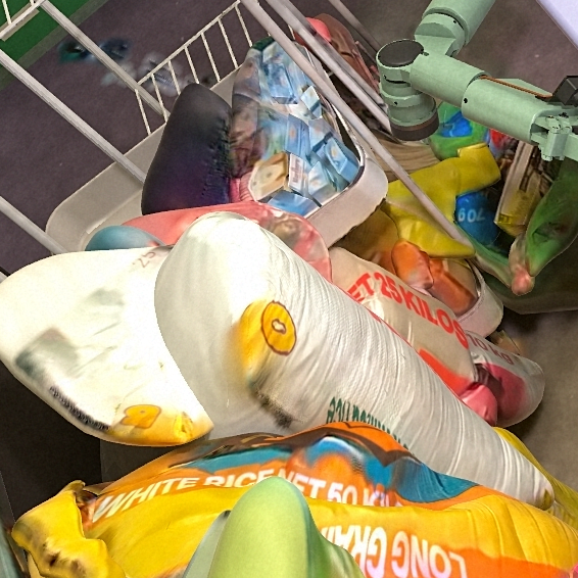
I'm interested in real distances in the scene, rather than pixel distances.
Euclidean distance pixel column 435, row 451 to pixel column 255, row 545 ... 0.6 m
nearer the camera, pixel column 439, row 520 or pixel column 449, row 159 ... pixel column 439, row 520
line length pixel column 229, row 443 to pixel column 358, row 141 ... 0.6 m
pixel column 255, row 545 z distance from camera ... 1.5 m
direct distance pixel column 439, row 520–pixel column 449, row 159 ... 0.7 m
